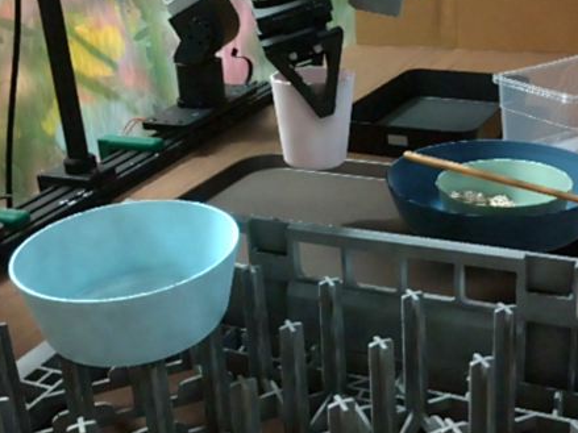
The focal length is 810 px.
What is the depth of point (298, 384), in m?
0.444
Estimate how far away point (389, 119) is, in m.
1.109
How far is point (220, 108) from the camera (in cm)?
107.1
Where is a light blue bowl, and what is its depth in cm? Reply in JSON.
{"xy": [95, 275], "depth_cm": 48.0}
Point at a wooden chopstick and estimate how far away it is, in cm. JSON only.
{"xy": [452, 165], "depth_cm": 75.2}
